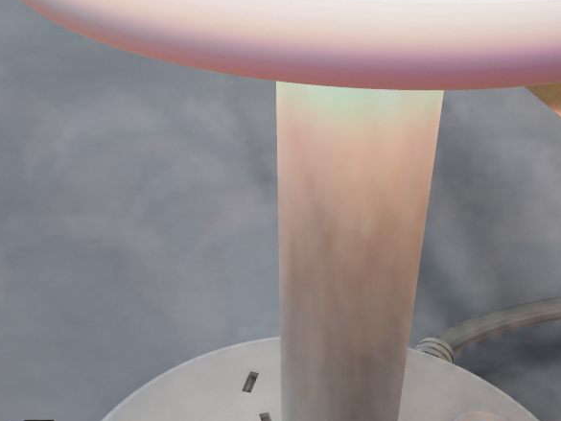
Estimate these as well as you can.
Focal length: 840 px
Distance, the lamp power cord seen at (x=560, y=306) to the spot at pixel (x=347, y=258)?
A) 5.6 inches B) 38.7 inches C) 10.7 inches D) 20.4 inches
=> A) 5.6 inches
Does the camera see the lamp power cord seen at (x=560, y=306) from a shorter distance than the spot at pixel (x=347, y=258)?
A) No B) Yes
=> A) No
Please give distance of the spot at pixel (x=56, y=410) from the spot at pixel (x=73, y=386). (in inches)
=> 0.4 inches
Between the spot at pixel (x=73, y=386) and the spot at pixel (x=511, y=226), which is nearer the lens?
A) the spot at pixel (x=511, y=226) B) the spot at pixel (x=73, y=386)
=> B) the spot at pixel (x=73, y=386)
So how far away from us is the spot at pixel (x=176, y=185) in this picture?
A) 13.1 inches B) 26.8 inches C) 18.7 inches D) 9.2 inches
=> A) 13.1 inches
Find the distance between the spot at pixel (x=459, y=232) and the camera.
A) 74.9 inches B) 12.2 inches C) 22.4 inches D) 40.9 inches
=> B) 12.2 inches
